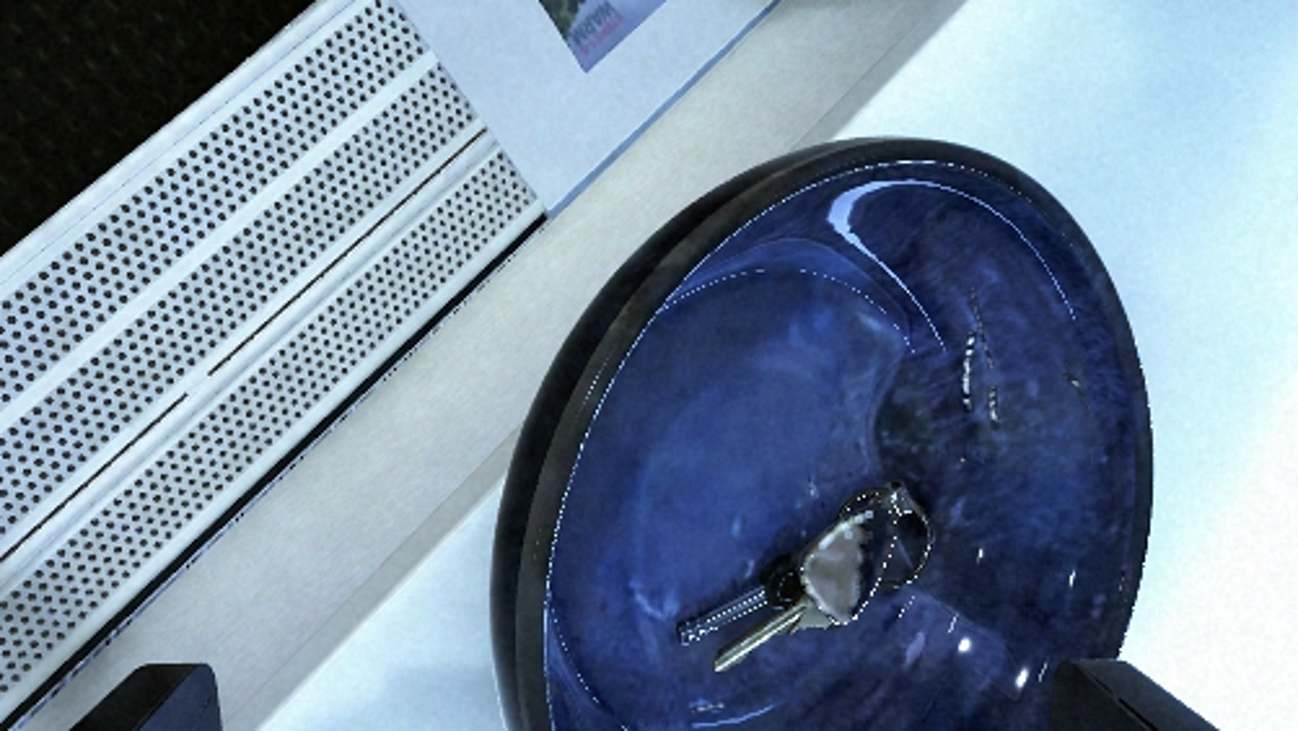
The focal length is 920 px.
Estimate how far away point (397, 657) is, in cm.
22.1
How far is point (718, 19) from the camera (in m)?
0.425
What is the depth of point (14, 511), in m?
0.323
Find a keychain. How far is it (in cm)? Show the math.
Position in the image: (864, 540)
Opposite edges: (785, 553), (836, 624)
Span in the image = √((836 − 785)² + (624 − 553)²) = 87 px
Physical span ≈ 2.4 cm
Depth = focal length × physical span ÷ span in the image = 920 × 2.4 ÷ 87 = 25.4 cm
